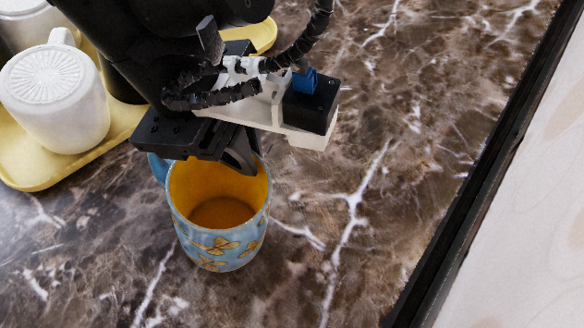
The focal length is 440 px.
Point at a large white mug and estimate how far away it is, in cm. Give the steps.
Location: (43, 80)
Opposite edges: (21, 126), (97, 69)
Span in the image = √((97 − 21)² + (126 − 69)²) = 95 px
Actual span ≈ 9.1 cm
Depth = focal length × actual span ÷ span in the image = 440 × 9.1 ÷ 95 = 42.1 cm
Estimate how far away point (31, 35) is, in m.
0.50
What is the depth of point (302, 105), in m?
0.27
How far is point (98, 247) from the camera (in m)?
0.45
